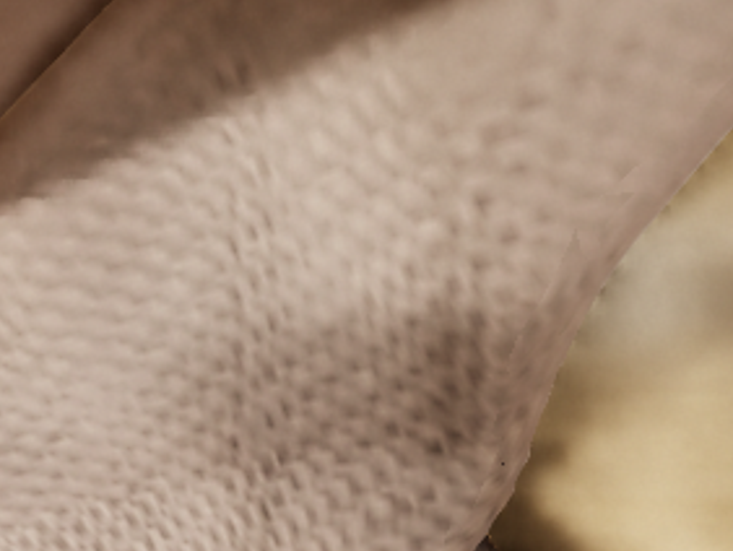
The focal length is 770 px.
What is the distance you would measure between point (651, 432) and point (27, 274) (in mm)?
106

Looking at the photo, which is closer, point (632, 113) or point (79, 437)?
point (632, 113)

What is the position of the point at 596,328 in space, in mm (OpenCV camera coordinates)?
(37, 9, 128)

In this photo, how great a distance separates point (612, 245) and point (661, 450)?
0.158ft

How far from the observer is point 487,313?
97mm

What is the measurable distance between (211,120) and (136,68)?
0.015 metres

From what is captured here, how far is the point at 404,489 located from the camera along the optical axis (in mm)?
118

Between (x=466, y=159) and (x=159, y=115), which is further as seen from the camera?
(x=159, y=115)

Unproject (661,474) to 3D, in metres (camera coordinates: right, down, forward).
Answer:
(0.047, 0.032, 0.127)

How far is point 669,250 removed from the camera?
0.119 m

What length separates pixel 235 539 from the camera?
0.446 ft

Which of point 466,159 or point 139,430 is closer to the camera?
point 466,159

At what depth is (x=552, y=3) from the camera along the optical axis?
7.8 cm

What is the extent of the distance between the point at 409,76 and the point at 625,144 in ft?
0.083

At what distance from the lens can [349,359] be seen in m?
0.118

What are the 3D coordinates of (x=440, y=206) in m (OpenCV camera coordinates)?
(0.009, -0.008, 0.094)

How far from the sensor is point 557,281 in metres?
0.094

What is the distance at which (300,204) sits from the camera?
113 mm

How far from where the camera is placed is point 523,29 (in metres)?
0.080

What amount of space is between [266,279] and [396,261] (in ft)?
0.089
